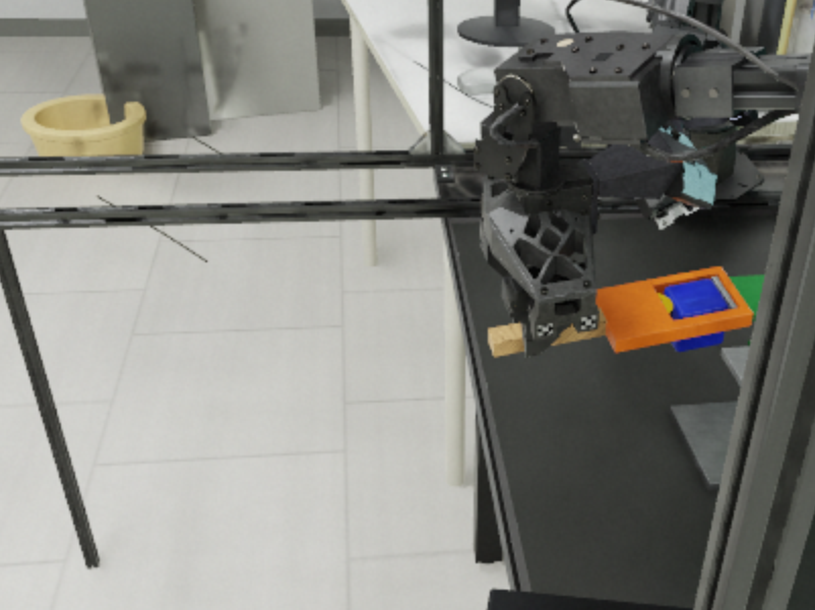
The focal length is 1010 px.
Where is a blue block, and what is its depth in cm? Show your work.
Pixel: (702, 293)
Edge pixels: (672, 303), (721, 293)
Span in the image = sqrt((721 - 672)^2 + (303 - 293)^2) = 50 px
Physical span: about 4.0 cm
Depth = focal length * physical span / span in the image = 1010 * 4.0 / 50 = 80.8 cm
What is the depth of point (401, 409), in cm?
222.5
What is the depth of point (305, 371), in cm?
233.2
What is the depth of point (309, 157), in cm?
140.8
